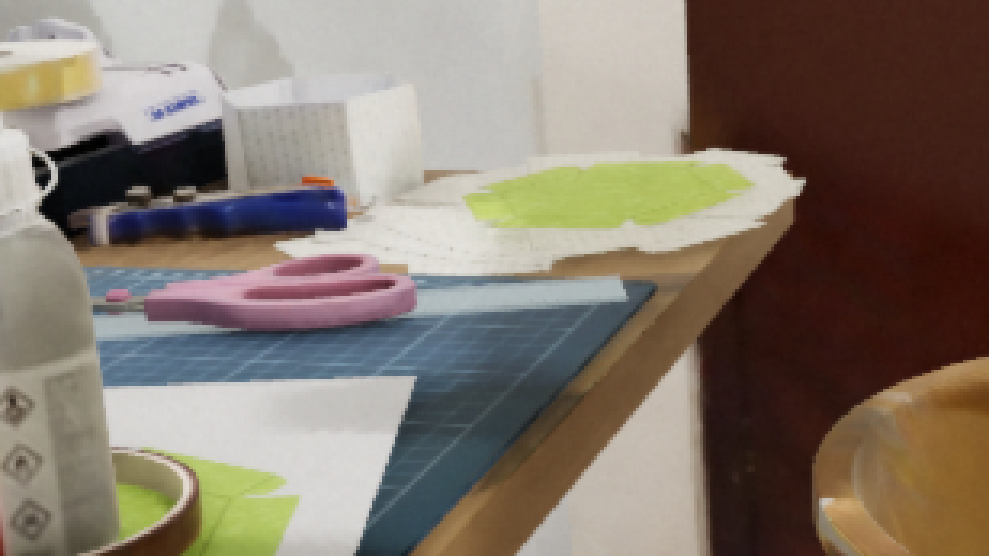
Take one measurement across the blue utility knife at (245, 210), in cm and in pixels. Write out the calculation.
Physical size: about 13.1 cm
Opposite edges: (67, 221), (346, 205)
Size in the image = sqrt((346 - 67)^2 + (221 - 205)^2) = 279 px
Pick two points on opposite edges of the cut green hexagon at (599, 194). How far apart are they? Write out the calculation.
Physical size: about 13.7 cm
Opposite edges: (466, 194), (744, 194)
Size in the image = 744 - 466 = 278 px
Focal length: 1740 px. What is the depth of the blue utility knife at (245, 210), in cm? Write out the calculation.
Depth = focal length * physical size / size in the image = 1740 * 13.1 / 279 = 81.7 cm
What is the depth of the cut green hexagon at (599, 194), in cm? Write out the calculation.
Depth = focal length * physical size / size in the image = 1740 * 13.7 / 278 = 85.7 cm
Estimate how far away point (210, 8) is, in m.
1.241
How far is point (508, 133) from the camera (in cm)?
181.1
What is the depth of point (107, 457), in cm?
44.3
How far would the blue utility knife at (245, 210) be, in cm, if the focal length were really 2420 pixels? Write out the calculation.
Depth = focal length * physical size / size in the image = 2420 * 13.1 / 279 = 113.6 cm
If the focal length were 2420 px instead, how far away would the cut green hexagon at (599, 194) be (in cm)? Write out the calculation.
Depth = focal length * physical size / size in the image = 2420 * 13.7 / 278 = 119.3 cm
